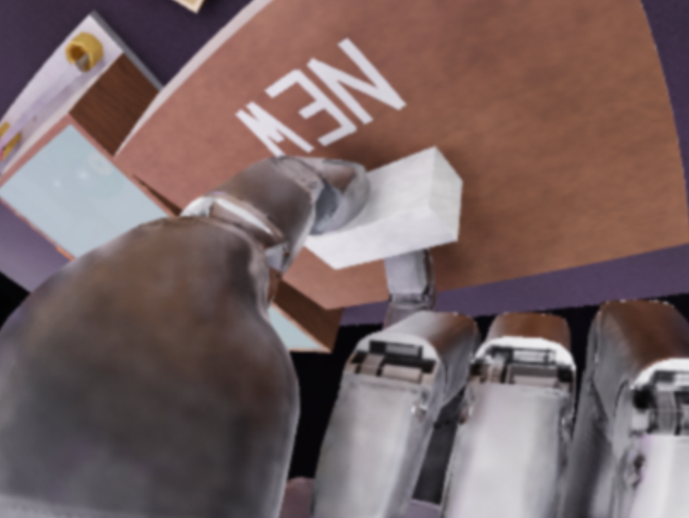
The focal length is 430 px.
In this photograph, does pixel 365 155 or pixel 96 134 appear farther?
pixel 96 134

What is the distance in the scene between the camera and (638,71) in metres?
0.078

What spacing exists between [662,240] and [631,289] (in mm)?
209

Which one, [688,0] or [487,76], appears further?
[688,0]

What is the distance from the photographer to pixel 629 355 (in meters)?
0.046

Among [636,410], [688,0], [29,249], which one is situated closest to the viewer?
[636,410]

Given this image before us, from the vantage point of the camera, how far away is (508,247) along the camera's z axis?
0.149 meters

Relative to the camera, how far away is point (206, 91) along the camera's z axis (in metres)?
0.117

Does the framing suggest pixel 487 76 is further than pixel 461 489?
Yes

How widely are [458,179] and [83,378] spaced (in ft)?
0.369

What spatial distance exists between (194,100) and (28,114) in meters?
0.224

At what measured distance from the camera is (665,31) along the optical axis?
0.447 feet

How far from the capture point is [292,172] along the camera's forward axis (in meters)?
0.098

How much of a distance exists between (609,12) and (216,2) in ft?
0.592

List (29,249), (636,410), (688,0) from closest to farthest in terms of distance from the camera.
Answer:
(636,410), (688,0), (29,249)

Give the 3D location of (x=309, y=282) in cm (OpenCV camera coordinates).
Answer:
(-1.7, 1.1, 20.8)

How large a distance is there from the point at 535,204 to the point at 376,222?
0.173 feet

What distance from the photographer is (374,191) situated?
126mm

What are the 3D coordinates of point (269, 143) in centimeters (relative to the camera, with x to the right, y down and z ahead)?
(-2.3, -3.6, 13.1)

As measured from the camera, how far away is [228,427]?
41 millimetres

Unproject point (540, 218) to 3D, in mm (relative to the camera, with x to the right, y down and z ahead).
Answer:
(64, -13, 131)

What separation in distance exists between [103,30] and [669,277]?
41.7 cm

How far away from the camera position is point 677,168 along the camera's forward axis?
0.317 ft
